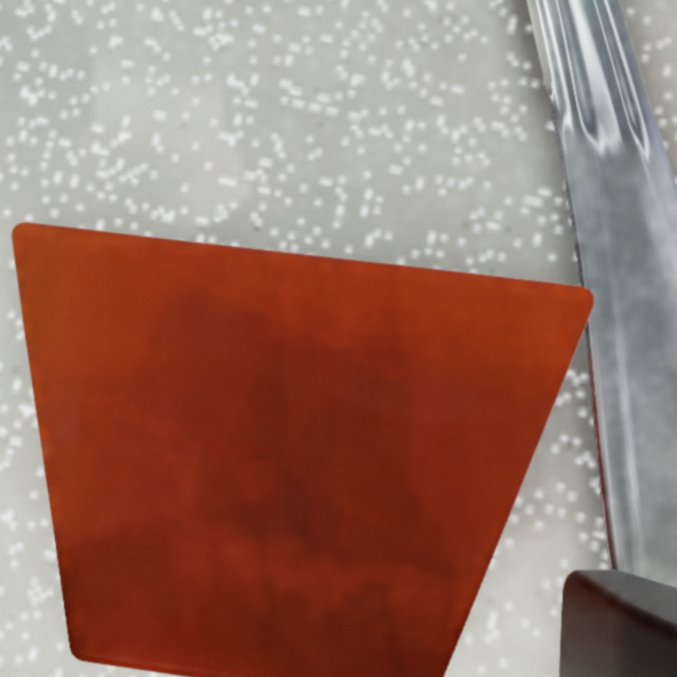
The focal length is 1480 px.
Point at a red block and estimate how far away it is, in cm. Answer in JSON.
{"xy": [357, 469], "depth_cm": 10.6}
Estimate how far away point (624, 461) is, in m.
0.14
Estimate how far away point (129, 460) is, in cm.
10.8
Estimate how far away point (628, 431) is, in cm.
14.0
